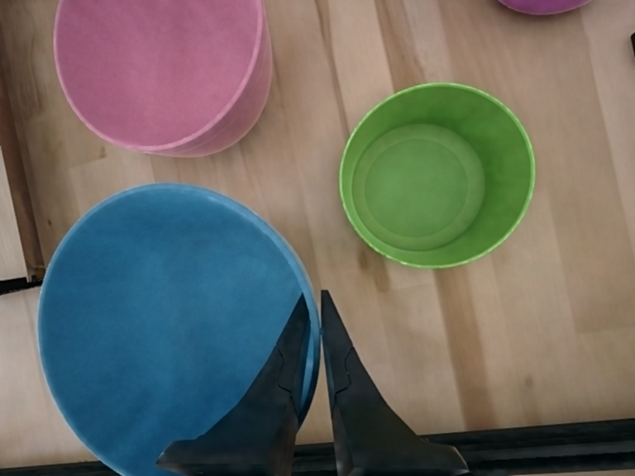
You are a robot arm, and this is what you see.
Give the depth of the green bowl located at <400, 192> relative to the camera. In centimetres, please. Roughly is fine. The camera is separated from the green bowl located at <400, 192> by 20 cm.
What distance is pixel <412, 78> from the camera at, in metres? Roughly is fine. Pixel <412, 78> is at a depth of 0.19 m.
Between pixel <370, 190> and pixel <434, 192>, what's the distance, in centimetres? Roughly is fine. The estimated distance from pixel <434, 192> to pixel <370, 190> is 5 cm.
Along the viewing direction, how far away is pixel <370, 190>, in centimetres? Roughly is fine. Seen from the camera, pixel <370, 190> lies at a depth of 20 cm.
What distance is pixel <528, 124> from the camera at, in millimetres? The distance from the camera to pixel <528, 124> is 183 mm.
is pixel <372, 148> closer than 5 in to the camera No
